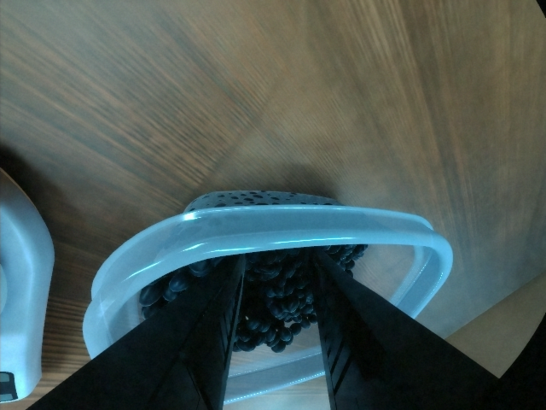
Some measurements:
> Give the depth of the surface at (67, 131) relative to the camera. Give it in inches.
3.4 in
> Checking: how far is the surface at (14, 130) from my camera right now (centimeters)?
8.1 cm
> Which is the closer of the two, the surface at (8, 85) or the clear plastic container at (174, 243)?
the clear plastic container at (174, 243)
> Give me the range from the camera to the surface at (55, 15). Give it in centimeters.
6.9 cm
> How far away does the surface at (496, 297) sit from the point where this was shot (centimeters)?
42.2 cm
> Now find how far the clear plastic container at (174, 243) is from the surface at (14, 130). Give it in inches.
4.3 in
